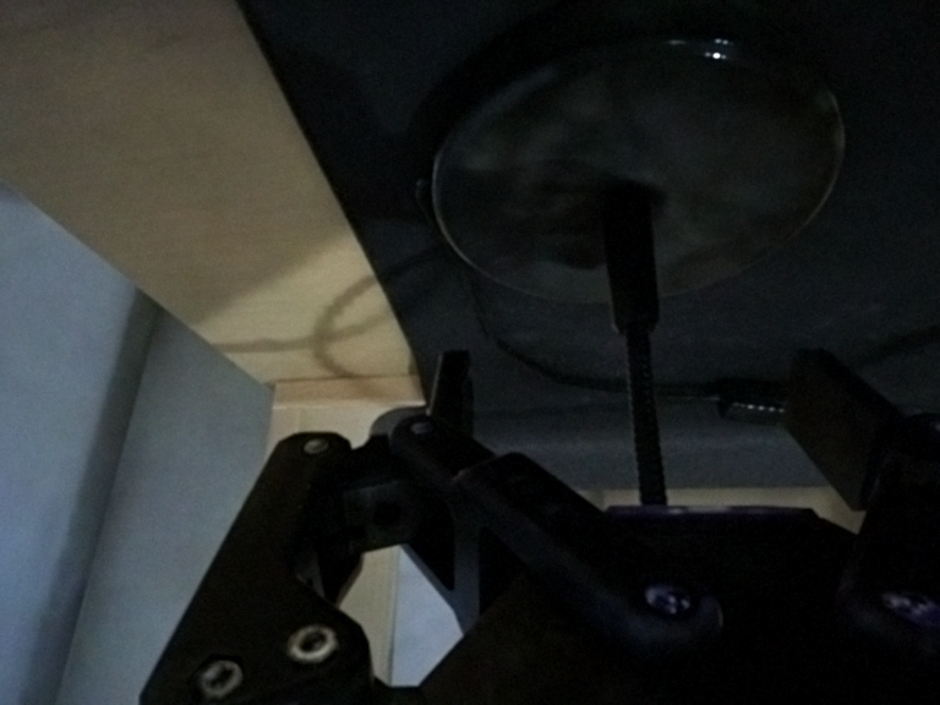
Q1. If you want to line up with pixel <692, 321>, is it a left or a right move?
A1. Right.

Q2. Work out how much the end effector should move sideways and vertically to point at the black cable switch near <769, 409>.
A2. Right 10.8 cm / down 8.5 cm.

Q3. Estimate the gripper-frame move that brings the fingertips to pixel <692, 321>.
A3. Right 6.2 cm / down 3.6 cm / forward 13.8 cm.

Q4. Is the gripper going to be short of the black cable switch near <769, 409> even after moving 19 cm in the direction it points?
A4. No.

